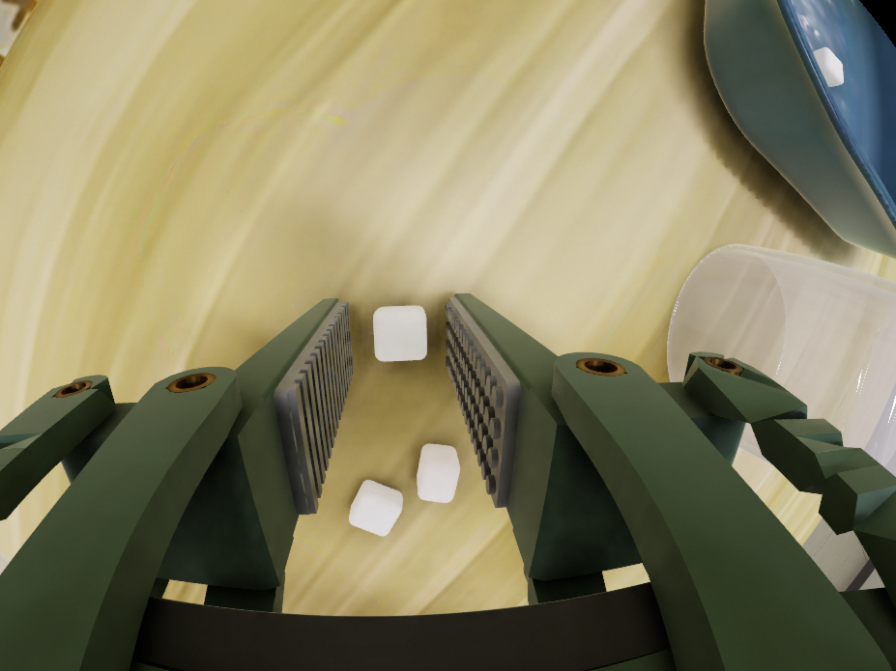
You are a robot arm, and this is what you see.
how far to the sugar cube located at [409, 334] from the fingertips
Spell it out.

six millimetres

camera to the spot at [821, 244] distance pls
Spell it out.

one hundred twenty millimetres

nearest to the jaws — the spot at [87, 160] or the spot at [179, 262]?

the spot at [179, 262]

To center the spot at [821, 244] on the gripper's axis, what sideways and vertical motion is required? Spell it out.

two hundred nine millimetres right, fifty-two millimetres up

